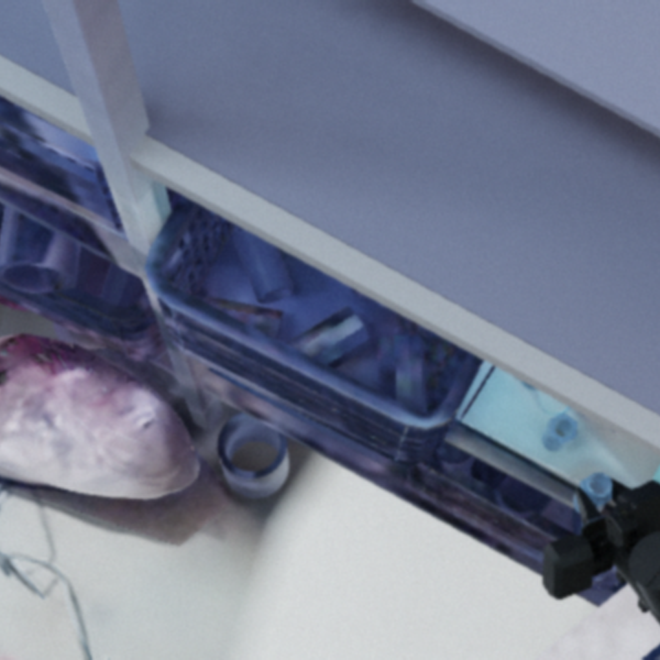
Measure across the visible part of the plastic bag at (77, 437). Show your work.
Physical size: about 18.4 cm
Edge pixels: (61, 487), (104, 357)
Size in the image = sqrt((104 - 61)^2 + (487 - 357)^2) = 137 px
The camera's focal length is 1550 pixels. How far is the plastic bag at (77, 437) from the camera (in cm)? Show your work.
Depth = focal length * physical size / size in the image = 1550 * 18.4 / 137 = 208.2 cm
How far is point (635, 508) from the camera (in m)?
1.424
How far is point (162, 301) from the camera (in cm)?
147.1
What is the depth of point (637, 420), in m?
1.221
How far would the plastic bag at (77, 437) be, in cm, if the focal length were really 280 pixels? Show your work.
Depth = focal length * physical size / size in the image = 280 * 18.4 / 137 = 37.6 cm
